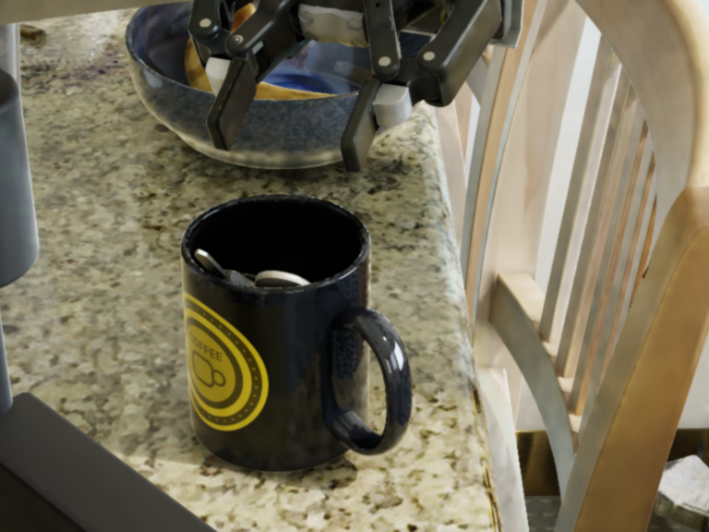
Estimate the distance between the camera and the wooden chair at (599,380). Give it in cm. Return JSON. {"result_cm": 108.0}
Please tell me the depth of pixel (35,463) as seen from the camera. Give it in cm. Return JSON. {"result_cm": 27.6}
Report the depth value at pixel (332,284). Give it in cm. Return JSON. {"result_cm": 68.2}
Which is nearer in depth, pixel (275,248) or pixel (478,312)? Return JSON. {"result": "pixel (275,248)"}
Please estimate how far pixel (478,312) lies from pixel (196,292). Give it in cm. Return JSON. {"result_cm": 66.2}
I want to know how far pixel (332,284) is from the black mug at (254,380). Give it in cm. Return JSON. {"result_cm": 5.6}
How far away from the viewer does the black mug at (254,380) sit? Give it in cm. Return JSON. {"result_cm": 69.9}
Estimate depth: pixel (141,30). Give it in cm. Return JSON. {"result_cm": 100.1}
